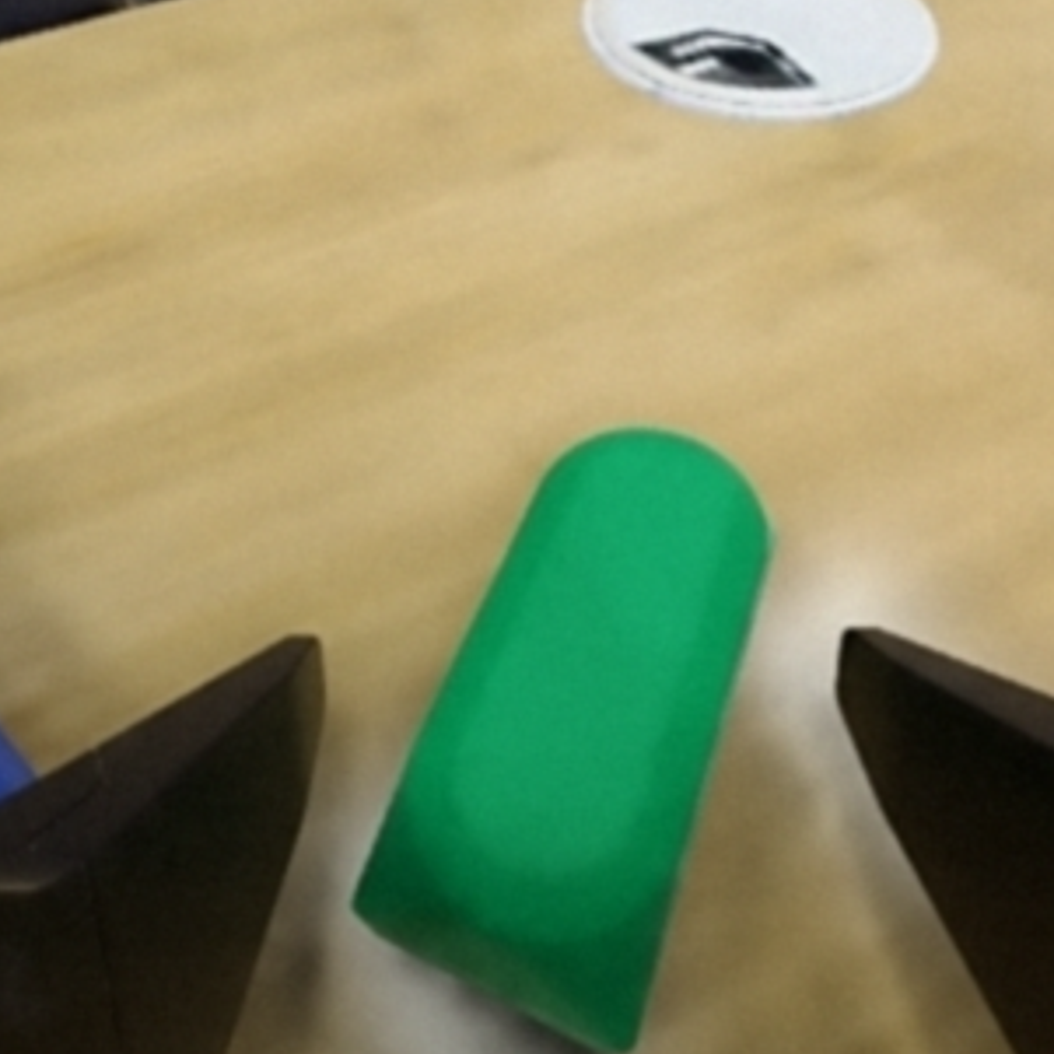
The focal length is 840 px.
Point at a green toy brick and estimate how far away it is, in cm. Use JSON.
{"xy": [551, 831], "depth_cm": 7.3}
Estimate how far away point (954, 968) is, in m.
0.100
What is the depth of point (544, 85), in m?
0.214
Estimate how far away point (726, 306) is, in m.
0.166
